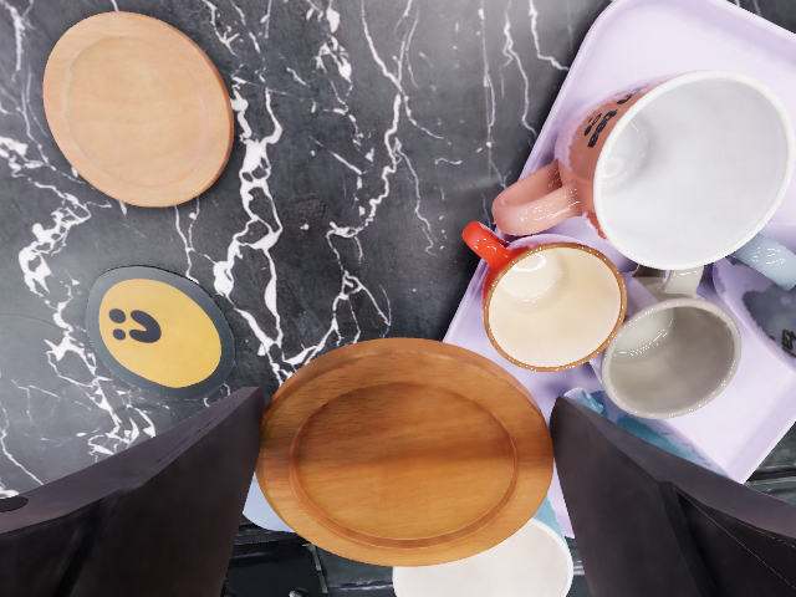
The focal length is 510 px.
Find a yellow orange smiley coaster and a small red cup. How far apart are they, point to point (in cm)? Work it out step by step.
Yellow orange smiley coaster: at (144, 305), depth ≈ 29.3 cm
Small red cup: at (550, 315), depth ≈ 27.5 cm
Offset across the image ≈ 23.0 cm
Depth offset = 29.3 - 27.5 = 1.8 cm
Total distance = sqrt(offset across the image^2 + depth offset^2) = sqrt(23.0^2 + 1.8^2) = 23.1 cm
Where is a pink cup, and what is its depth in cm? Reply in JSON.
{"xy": [724, 166], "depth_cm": 20.6}
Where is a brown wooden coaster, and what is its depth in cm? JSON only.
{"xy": [341, 464], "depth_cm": 15.5}
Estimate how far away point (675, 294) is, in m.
0.24
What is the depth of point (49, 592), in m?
0.07
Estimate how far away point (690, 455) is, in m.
0.24
